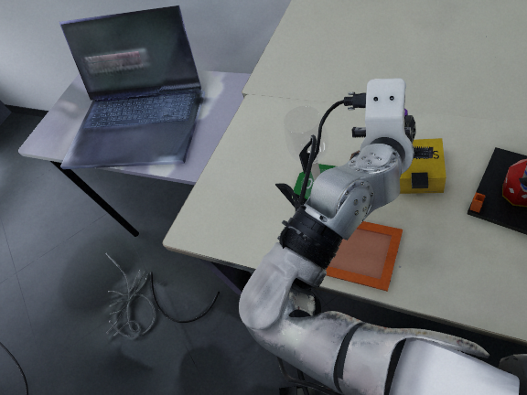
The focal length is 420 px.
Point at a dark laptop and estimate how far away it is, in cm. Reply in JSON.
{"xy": [159, 118], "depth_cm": 120.3}
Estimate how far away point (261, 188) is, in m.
0.81
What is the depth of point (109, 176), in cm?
200.1
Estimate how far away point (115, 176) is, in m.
1.99
